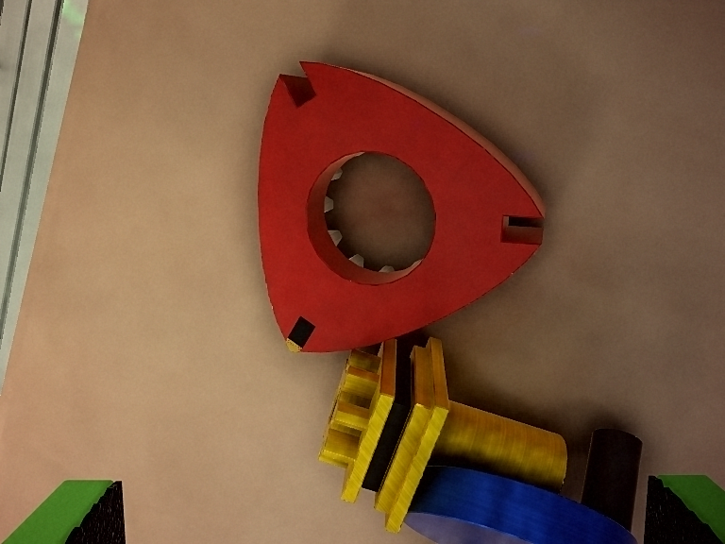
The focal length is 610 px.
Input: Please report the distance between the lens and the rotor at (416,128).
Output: about 15.8 centimeters
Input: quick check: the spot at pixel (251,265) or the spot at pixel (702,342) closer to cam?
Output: the spot at pixel (702,342)
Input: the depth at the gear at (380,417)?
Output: about 16.1 centimeters
